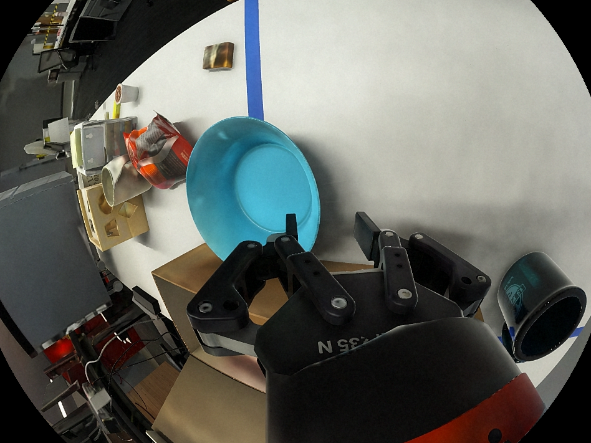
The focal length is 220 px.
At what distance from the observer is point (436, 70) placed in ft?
0.508

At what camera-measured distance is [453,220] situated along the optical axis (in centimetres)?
20.0

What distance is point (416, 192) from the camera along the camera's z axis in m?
0.210

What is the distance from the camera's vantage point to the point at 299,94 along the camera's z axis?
22.6 cm

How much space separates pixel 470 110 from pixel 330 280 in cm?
22.4

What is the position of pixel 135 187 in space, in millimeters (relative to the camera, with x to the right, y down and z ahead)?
(-320, -65, 359)

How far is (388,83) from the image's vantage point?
0.599 ft

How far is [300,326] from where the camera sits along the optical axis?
70 mm

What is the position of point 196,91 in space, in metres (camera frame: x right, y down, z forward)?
(-0.156, -0.205, 0.282)

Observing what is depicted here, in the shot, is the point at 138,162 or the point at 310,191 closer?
the point at 310,191

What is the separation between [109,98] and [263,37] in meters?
0.567

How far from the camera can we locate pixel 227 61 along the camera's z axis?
234 mm

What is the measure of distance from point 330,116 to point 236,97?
0.135 m

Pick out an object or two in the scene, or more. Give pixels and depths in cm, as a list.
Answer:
- beige cup [119,174]: 30.6 cm
- wooden shape sorter box [126,226]: 41.4 cm
- small white cup [132,96]: 33.6 cm
- red chip bag [164,164]: 29.3 cm
- dark teal mug [534,277]: 12.9 cm

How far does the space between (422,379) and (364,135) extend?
227mm

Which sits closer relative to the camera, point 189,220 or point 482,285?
point 482,285

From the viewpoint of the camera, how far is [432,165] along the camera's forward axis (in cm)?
19.3

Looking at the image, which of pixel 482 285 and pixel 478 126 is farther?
pixel 478 126
